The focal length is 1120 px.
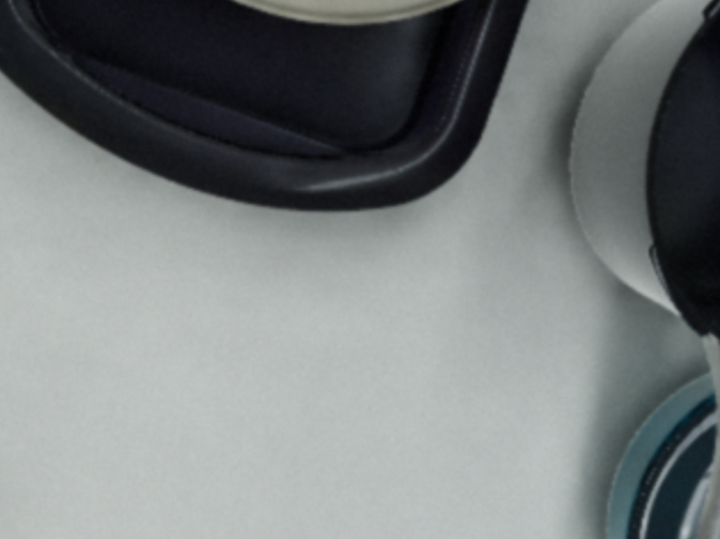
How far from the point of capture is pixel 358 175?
326 mm

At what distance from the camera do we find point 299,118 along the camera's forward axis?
13.84 inches

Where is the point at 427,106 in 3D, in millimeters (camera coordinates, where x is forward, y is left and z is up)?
(350, -21, 50)

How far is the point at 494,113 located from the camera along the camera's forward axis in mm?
363

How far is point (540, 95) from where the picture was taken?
1.199 ft

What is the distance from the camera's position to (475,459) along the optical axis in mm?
374

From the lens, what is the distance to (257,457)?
14.24 inches

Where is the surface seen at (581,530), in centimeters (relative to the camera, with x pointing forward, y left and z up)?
(38.3, -7.6, -9.0)

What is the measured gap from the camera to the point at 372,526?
37.0 centimetres

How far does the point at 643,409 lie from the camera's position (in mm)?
383

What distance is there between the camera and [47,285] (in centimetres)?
34.5
